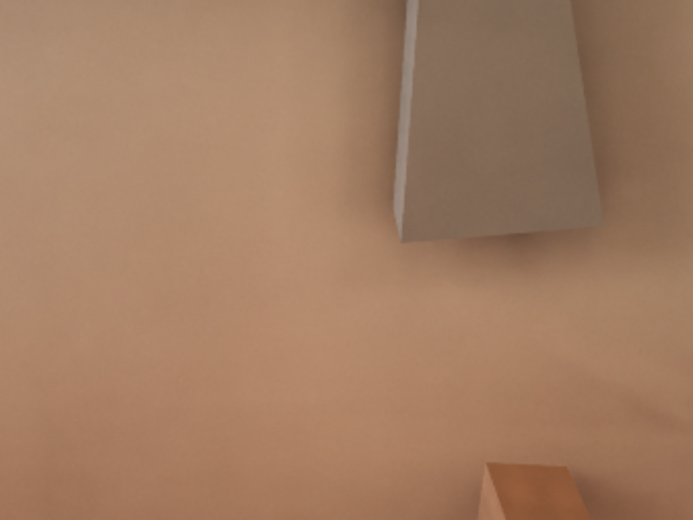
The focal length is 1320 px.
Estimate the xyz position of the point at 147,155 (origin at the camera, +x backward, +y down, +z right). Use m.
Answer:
(-0.587, -0.047, -0.090)

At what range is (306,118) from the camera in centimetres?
58.7

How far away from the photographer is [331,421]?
0.649m

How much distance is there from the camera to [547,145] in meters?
0.563

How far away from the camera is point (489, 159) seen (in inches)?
22.19

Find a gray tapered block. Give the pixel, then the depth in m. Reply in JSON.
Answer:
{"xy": [483, 104], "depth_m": 0.553}

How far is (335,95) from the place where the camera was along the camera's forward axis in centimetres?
58.4

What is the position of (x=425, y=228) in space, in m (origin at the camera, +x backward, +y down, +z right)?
(-0.573, -0.014, 0.034)

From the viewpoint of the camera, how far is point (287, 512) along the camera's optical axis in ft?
2.190

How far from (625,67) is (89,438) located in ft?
1.004

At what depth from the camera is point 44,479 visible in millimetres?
648

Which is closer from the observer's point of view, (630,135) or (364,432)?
(630,135)

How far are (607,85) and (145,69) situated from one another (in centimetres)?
20.4

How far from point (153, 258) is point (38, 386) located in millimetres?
88

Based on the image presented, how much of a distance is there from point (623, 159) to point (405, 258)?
0.107 meters

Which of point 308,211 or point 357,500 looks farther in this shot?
point 357,500

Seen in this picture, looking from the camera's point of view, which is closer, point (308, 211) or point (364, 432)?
point (308, 211)

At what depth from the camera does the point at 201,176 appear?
59.3 centimetres
